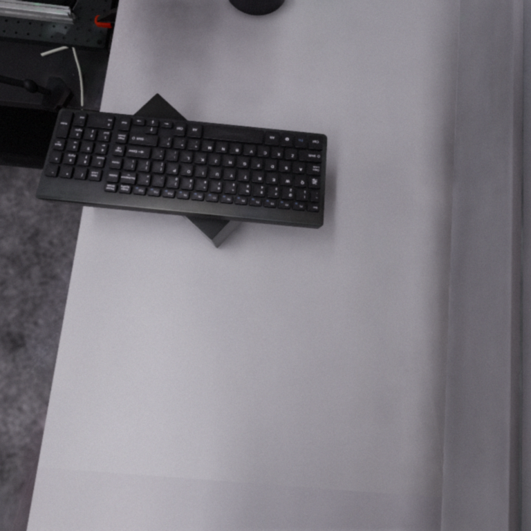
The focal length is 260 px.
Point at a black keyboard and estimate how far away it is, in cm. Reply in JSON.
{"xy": [71, 174], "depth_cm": 33.5}
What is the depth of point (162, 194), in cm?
33.3
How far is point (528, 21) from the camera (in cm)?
37.3
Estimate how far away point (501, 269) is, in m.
0.356
